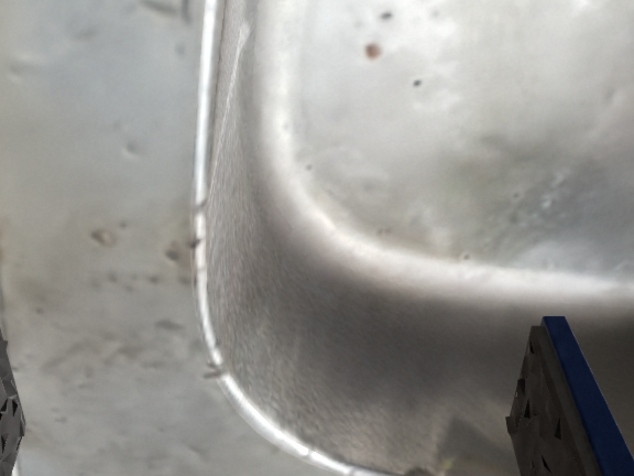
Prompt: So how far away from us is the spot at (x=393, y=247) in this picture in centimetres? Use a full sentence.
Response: In this image, the depth of the spot at (x=393, y=247) is roughly 37.4cm.

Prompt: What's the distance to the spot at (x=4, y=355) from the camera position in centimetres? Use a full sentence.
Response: The range from the camera to the spot at (x=4, y=355) is 13.8cm.

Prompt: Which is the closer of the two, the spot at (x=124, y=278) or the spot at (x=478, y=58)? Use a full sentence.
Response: Comparing the spot at (x=124, y=278) with the spot at (x=478, y=58), the nearer to the camera is the spot at (x=124, y=278).

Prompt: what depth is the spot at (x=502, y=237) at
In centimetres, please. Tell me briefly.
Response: The spot at (x=502, y=237) appears at a camera distance of 37.6cm.

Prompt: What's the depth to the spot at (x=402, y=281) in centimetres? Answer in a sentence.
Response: The distance from the camera to the spot at (x=402, y=281) comes out to 37.8cm.

